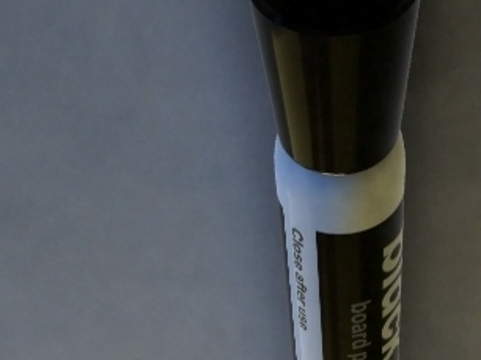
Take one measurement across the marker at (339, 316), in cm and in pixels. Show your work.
Real span ≈ 1.7 cm
Edge pixels: (289, 318), (400, 314)
Apparent span = √((400 − 289)² + (318 − 314)²) = 111 px
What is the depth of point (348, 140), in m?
0.119
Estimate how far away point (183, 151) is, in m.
0.146
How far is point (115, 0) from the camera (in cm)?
12.5
